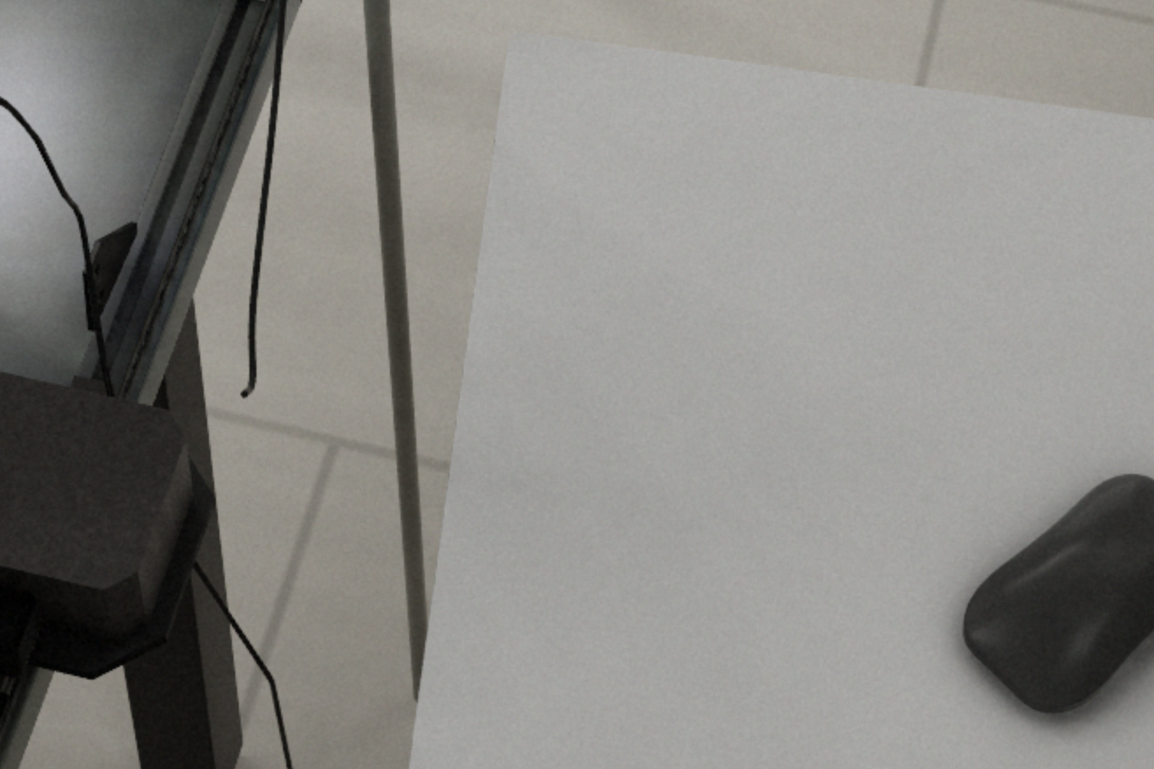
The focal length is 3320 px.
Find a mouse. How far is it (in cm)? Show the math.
Position in the image: (1045, 634)
Endpoints: (1041, 534), (1143, 649)
Span in the image = √((1143 − 1041)² + (649 − 534)²) = 154 px
True span ≈ 6.1 cm
Depth = focal length × true span ÷ span in the image = 3320 × 6.1 ÷ 154 = 131.5 cm
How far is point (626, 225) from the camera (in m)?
1.473
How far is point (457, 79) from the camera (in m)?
2.414
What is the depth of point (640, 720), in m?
1.332
